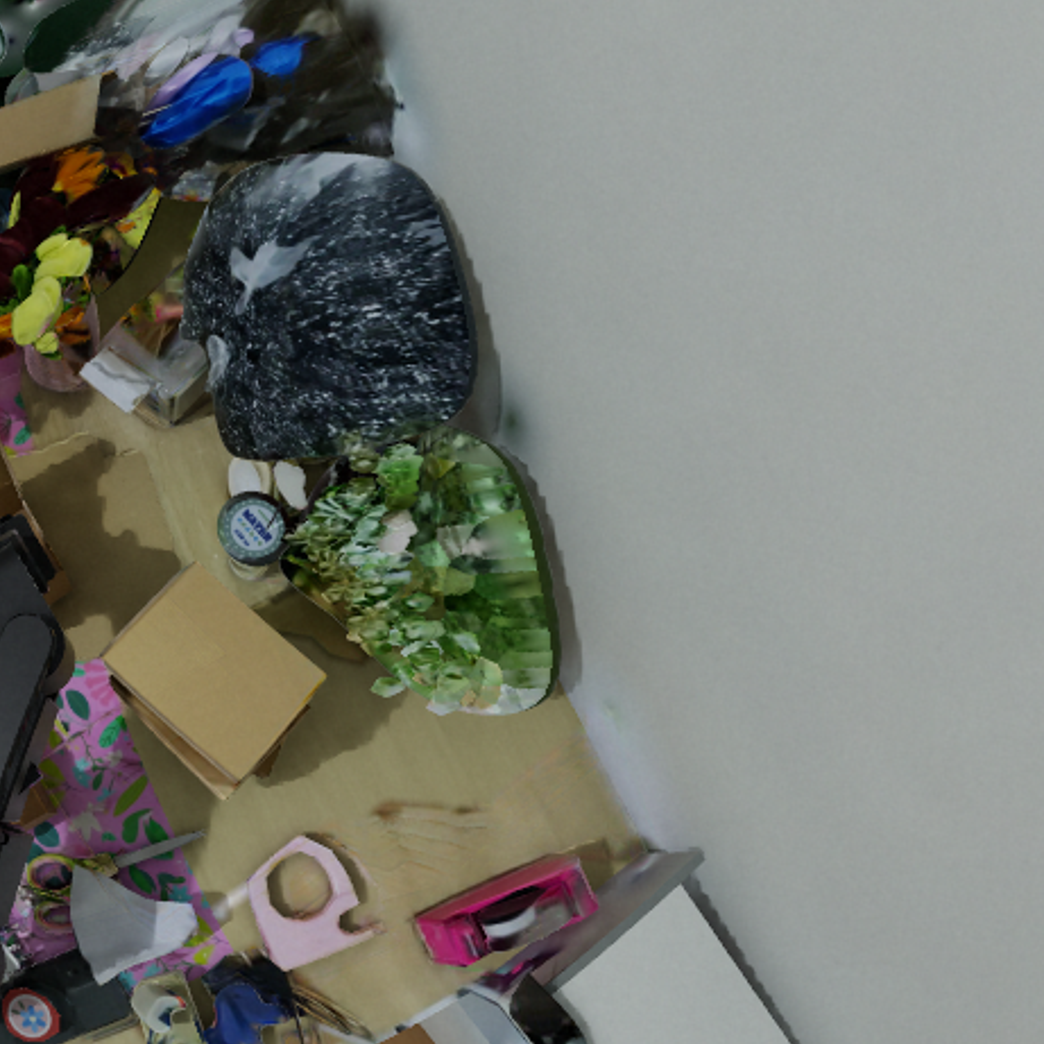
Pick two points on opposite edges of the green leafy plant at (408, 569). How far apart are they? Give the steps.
Actual size ≈ 25.3 cm
Edges: (280, 569), (550, 569)
Size in the image = 550 - 280 = 270 px
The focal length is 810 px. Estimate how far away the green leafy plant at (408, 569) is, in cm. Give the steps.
Distance = focal length * actual size / size in the image = 810 * 25.3 / 270 = 75.9 cm
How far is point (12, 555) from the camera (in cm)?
52.4
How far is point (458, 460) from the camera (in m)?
0.758
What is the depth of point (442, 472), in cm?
75.8
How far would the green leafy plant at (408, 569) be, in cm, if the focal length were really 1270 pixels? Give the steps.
Distance = focal length * actual size / size in the image = 1270 * 25.3 / 270 = 119.0 cm
